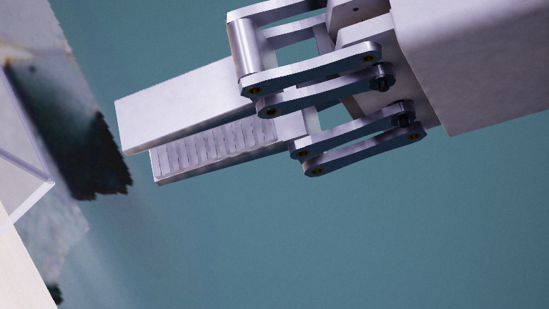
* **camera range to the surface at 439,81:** 57.7cm
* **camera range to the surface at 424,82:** 57.5cm
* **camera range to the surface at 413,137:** 62.6cm
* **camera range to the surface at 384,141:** 62.3cm
